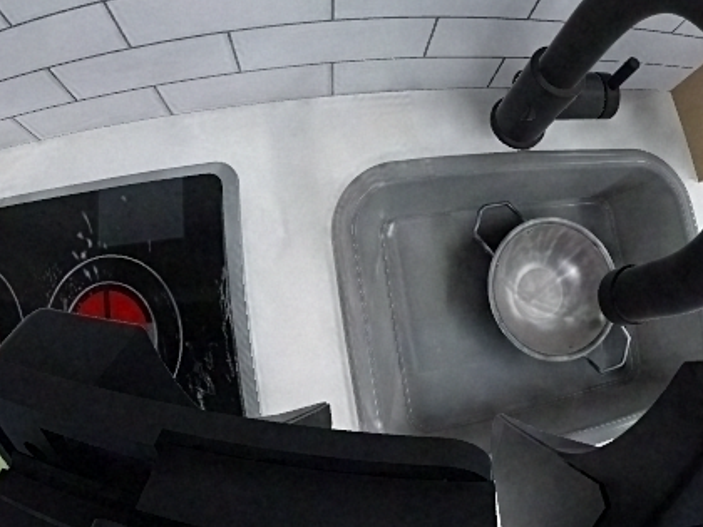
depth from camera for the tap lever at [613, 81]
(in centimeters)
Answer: 22.6
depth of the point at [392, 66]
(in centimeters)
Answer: 25.4
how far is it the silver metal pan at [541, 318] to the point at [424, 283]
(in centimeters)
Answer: 8.8
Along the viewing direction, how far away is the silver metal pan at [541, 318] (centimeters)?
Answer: 32.4
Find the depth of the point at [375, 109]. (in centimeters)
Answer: 28.1
